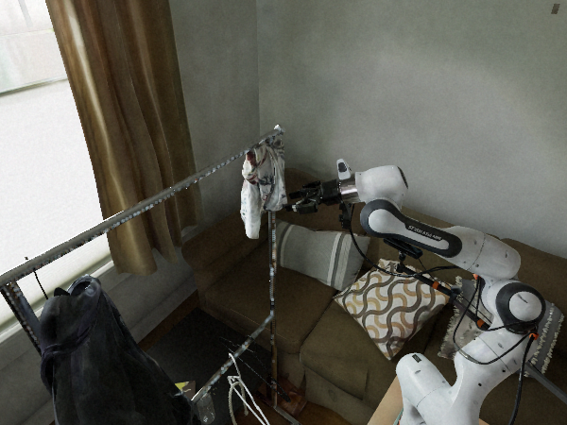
What distance separates the white patterned garment seen at 260,163 from the white hanger seen at 230,377? Report lengths in metres. Answer: Approximately 0.95 meters.
Are the camera and the white patterned garment seen at 260,163 separated by more than 0.5 meters? Answer: Yes.
From the camera, how far is the clothes rack seen at 4,280? Report lengths in metres. Answer: Approximately 0.58 meters.
Depth to the white hanger seen at 230,377, please. Report lengths in metres. Answer: Approximately 1.49 meters.
